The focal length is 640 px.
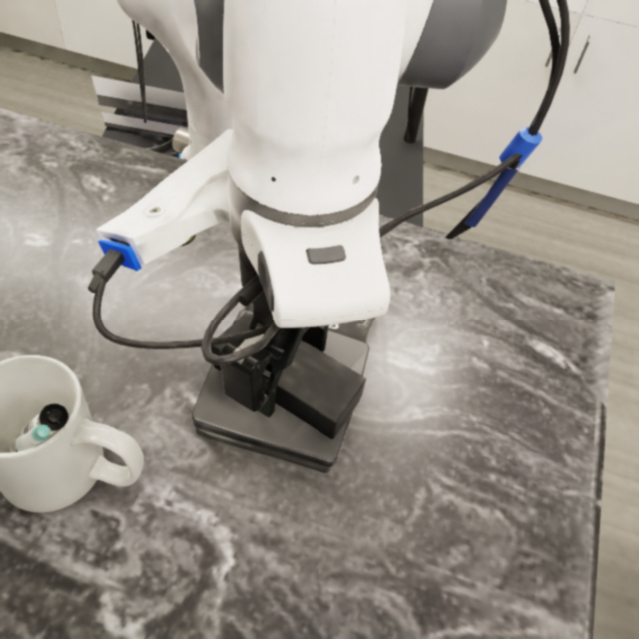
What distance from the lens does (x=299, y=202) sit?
0.334 m

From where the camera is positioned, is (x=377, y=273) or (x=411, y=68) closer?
(x=377, y=273)

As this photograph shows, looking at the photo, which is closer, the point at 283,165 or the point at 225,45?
the point at 225,45

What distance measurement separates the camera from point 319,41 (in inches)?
10.59

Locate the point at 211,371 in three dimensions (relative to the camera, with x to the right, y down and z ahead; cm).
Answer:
(-9.3, 4.5, 55.2)

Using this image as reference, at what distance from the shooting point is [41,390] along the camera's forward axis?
19.55 inches

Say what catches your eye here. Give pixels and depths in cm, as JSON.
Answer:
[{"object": "white marker", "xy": [44, 434], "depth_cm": 40.0}, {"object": "black kitchen scale", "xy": [295, 437], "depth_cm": 51.8}]

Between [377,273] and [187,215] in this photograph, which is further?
[187,215]

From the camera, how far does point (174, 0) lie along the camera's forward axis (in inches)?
27.23

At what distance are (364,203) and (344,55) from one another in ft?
0.312

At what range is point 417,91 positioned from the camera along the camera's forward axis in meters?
1.157

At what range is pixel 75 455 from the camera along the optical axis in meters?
0.460

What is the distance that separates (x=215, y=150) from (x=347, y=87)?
18.3cm

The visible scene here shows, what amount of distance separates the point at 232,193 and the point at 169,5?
442mm

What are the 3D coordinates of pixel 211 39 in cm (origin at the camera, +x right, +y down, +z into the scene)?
(-5.6, -14.5, 33.3)

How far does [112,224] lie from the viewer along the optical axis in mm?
397

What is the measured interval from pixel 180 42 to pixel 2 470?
20.19 inches

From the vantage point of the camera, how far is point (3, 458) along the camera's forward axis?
1.372ft
